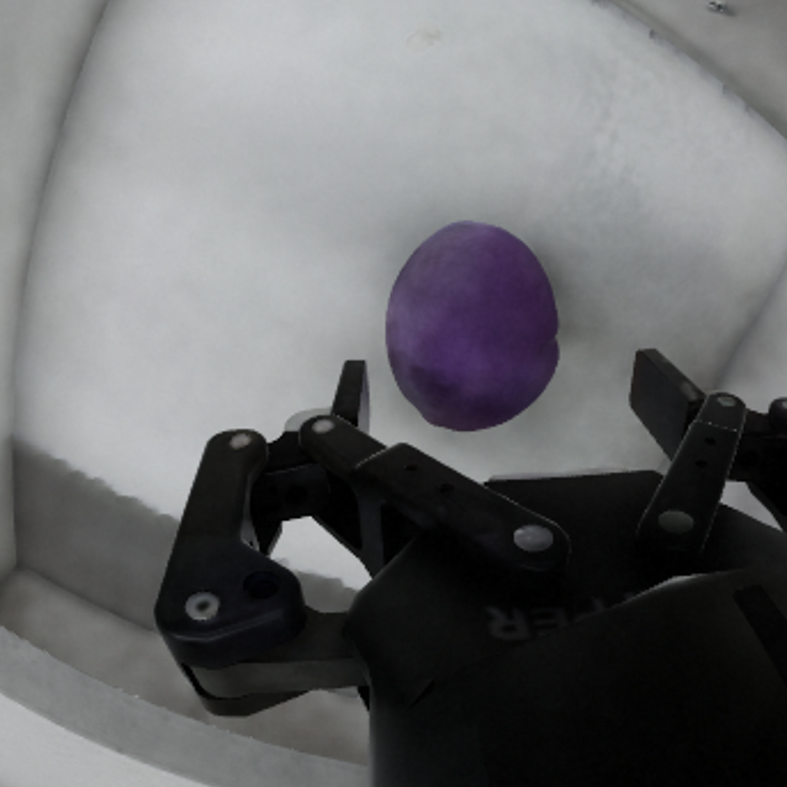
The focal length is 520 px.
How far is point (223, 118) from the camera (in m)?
0.203
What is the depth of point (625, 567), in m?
0.072
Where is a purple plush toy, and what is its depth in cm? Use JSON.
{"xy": [492, 304], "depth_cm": 17.3}
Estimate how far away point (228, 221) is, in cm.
21.8
